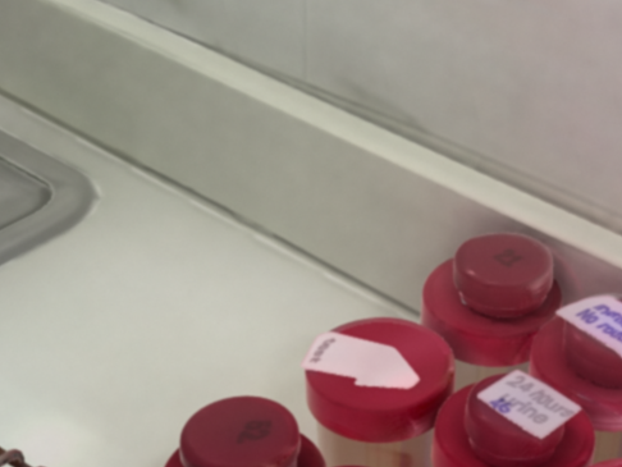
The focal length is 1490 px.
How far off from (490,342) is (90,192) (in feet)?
0.86

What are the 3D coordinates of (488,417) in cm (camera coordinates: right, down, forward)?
(5.8, 6.1, 49.0)

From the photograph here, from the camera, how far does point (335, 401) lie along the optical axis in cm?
52.3

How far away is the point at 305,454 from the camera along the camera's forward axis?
0.50 m

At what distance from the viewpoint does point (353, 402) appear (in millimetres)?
522

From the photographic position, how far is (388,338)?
0.55 metres

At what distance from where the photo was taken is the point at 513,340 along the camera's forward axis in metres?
0.56

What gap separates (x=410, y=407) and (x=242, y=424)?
0.212 feet

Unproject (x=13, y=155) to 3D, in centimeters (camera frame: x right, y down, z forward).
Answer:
(-15.2, -4.0, 77.3)

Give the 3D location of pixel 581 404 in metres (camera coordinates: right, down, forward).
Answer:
(0.096, 0.061, 0.527)

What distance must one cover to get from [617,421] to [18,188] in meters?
0.35

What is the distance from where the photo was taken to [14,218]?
0.73 m

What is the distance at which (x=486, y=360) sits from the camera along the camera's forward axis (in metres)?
0.56

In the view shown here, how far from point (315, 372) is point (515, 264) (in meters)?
0.09

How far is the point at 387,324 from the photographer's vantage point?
0.56 meters

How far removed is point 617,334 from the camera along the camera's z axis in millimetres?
528
